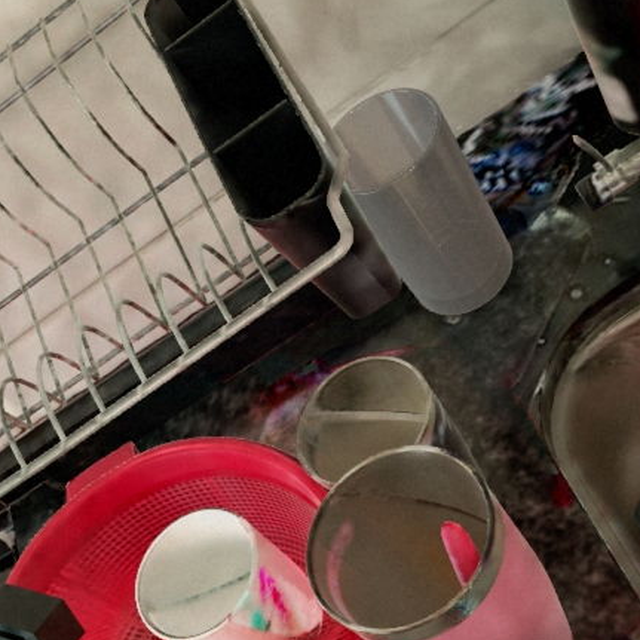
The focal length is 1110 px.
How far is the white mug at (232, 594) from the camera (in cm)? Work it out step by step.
True size ≈ 9.3 cm
Opposite edges: (153, 631), (296, 565)
Size in the image = √((296 - 153)² + (631 - 565)²) = 157 px
Distance from the camera = focal length × true size / size in the image = 1110 × 9.3 / 157 = 65.8 cm
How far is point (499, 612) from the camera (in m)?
0.493
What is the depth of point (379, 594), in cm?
55.9
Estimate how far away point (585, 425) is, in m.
0.733
